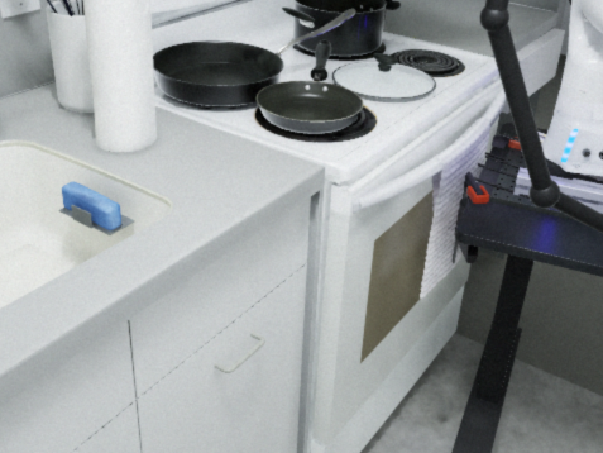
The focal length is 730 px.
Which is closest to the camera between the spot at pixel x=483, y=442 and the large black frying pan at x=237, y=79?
The large black frying pan at x=237, y=79.

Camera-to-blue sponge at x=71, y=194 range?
Approximately 1.19 m.

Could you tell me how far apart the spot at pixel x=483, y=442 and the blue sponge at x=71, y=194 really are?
Approximately 1.18 m.

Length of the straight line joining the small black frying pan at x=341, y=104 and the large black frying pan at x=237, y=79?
Approximately 0.25 m.

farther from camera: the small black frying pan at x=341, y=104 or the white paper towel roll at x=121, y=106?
The small black frying pan.

